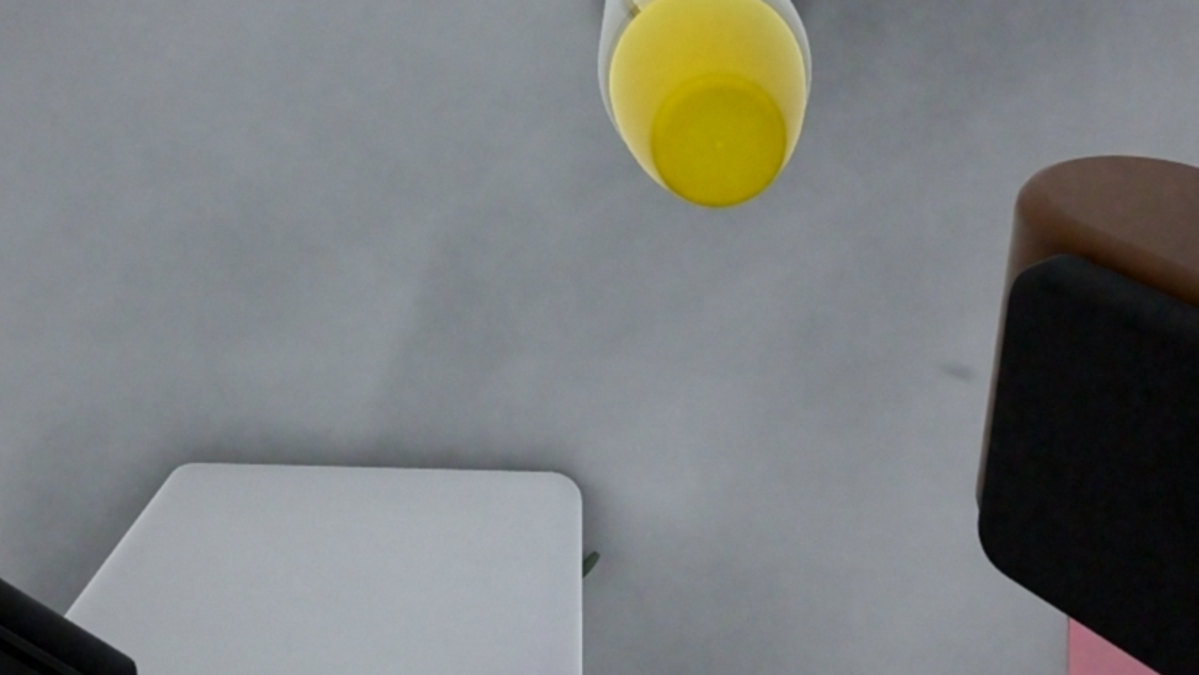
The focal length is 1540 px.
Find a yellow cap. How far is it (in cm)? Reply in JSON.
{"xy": [701, 99], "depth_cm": 13.8}
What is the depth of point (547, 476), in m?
0.297
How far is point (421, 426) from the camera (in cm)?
29.9
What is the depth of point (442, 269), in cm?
28.8
